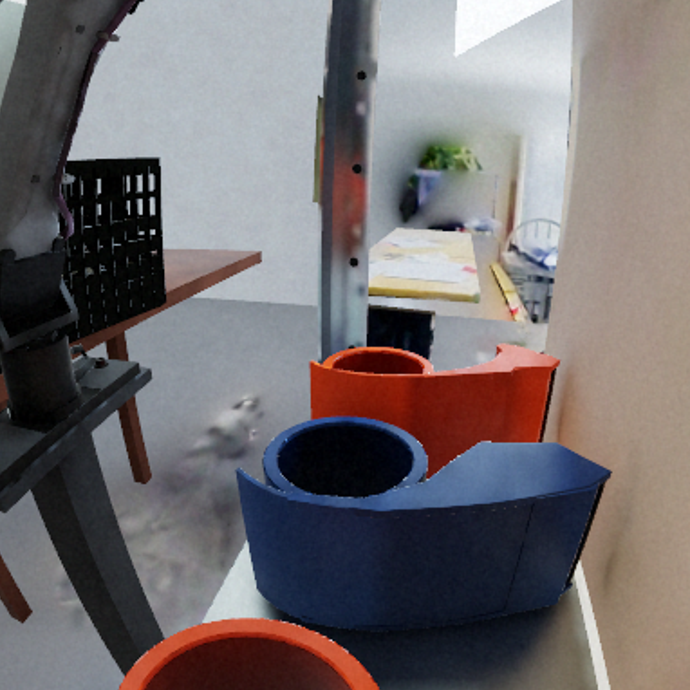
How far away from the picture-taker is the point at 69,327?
0.66m

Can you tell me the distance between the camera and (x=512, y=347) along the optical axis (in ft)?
1.00

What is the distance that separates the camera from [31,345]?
0.32 metres

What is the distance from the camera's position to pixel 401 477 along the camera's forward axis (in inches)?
9.06

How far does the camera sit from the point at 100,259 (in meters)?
0.70

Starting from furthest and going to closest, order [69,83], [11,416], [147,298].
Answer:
[147,298] → [11,416] → [69,83]

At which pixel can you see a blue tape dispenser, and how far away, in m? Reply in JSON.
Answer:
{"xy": [508, 550], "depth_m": 0.172}

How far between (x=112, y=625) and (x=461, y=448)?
43.1 centimetres

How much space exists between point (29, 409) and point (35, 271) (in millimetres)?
104

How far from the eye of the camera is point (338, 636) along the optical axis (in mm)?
184

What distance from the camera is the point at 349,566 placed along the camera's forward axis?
6.77 inches

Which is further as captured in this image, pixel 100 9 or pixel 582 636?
pixel 100 9

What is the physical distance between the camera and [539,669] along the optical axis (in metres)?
0.16

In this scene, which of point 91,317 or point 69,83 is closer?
point 69,83

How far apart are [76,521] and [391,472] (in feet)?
1.01

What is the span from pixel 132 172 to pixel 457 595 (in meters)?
0.79

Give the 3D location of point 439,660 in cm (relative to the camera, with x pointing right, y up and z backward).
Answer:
(3.6, -13.3, -17.0)

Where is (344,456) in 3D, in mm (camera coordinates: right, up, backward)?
(-1, -58, -247)
